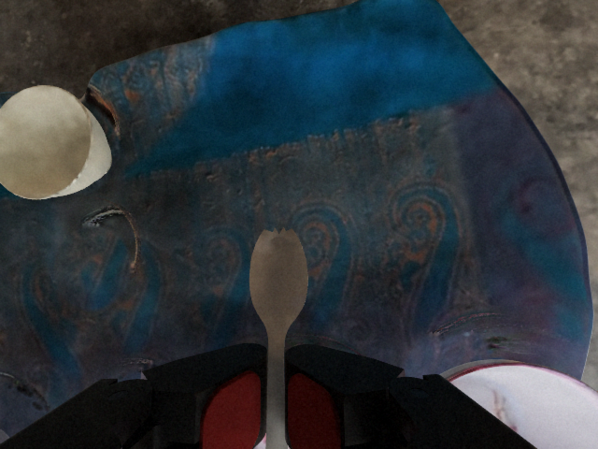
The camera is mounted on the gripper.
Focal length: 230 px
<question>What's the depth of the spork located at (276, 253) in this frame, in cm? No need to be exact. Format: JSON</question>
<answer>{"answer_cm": 14}</answer>
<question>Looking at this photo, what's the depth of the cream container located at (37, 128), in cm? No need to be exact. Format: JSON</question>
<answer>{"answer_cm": 21}</answer>
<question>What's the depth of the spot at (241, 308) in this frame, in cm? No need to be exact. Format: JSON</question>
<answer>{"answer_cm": 22}</answer>
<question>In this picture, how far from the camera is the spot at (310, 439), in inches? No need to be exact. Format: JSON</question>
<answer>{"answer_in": 4}</answer>
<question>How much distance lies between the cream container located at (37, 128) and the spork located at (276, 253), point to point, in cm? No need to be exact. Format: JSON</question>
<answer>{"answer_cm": 27}</answer>
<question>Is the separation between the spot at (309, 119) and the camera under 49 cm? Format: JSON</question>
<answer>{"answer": true}</answer>
